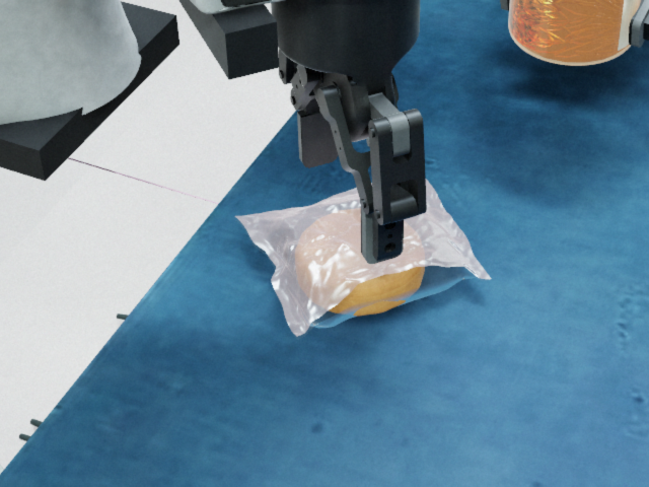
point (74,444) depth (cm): 74
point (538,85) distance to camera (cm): 96
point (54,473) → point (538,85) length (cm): 44
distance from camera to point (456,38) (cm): 101
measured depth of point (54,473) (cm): 72
